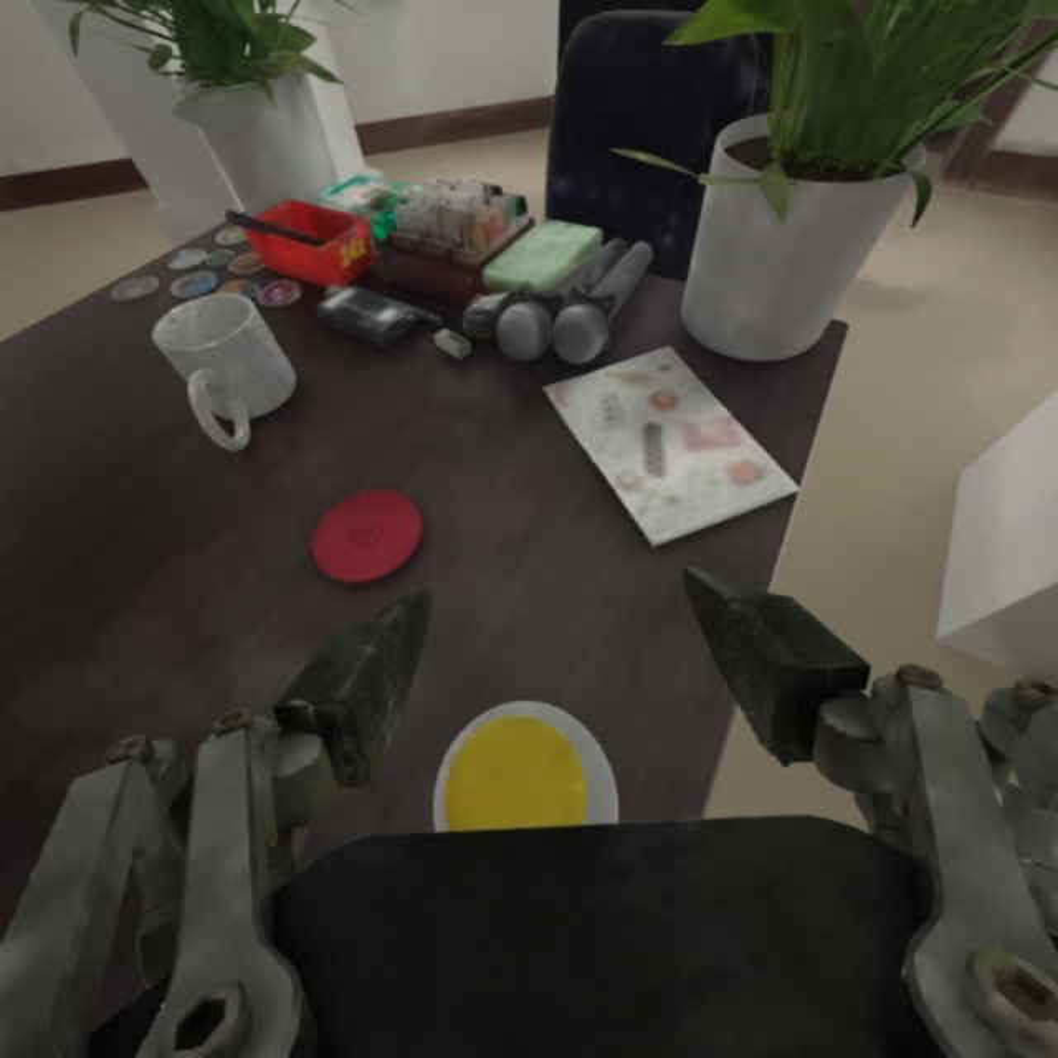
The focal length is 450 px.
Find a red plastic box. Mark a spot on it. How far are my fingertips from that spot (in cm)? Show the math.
Where the fingertips would meet: pixel (554, 581), depth ≈ 14.1 cm
Red plastic box: pixel (351, 250), depth ≈ 56.8 cm
Ahead = object depth - fingertip depth = 56.8 - 14.1 = 42.7 cm
Right of the fingertips ≈ -23.3 cm
Down from the fingertips ≈ -36.9 cm
Distance = sqrt(ahead^2 + right^2 + down^2) = sqrt(42.7^2 + (-23.3)^2 + (-36.9)^2) = 61.1 cm
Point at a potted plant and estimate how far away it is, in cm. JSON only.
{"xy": [752, 295], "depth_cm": 40.6}
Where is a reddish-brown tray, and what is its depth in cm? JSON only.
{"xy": [404, 271], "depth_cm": 55.8}
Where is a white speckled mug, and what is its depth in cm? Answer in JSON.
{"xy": [252, 386], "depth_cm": 43.1}
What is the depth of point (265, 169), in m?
0.61
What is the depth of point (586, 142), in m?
0.78
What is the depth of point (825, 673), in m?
0.07
